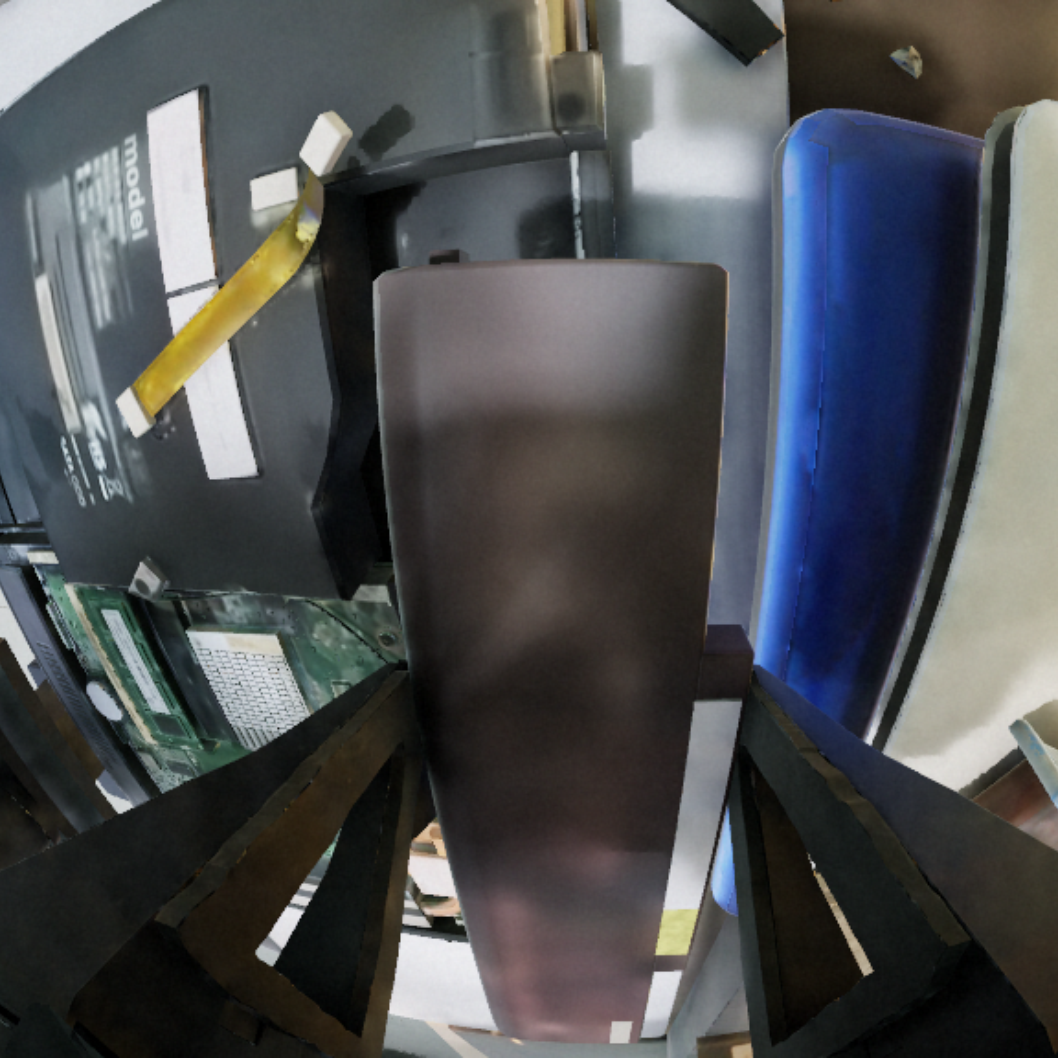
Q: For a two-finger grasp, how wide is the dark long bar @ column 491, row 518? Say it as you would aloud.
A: fifty millimetres
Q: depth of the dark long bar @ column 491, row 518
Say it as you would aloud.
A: seventy-three millimetres
